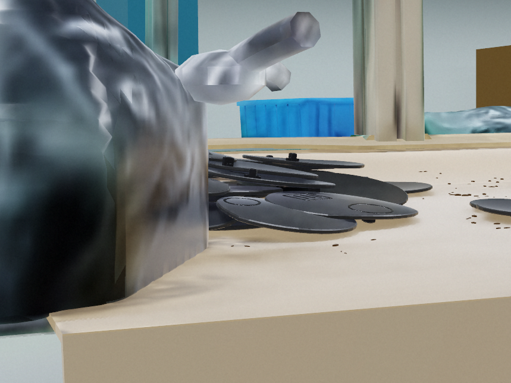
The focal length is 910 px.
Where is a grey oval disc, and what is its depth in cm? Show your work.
Pixel: (312, 204)
Edge pixels: (265, 196), (413, 216)
Size in pixels = √((413 - 265)² + (216 - 196)²) = 149 px
True size ≈ 6.1 cm
Depth = focal length × true size / size in pixels = 910 × 6.1 / 149 = 37.3 cm
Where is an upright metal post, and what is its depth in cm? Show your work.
Pixel: (374, 37)
Edge pixels: (352, 34), (423, 33)
Size in pixels = √((423 - 352)² + (34 - 33)²) = 71 px
True size ≈ 5.4 cm
Depth = focal length × true size / size in pixels = 910 × 5.4 / 71 = 69.2 cm
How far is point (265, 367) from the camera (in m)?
0.204
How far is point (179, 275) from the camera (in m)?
0.260
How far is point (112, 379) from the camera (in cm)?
19.3
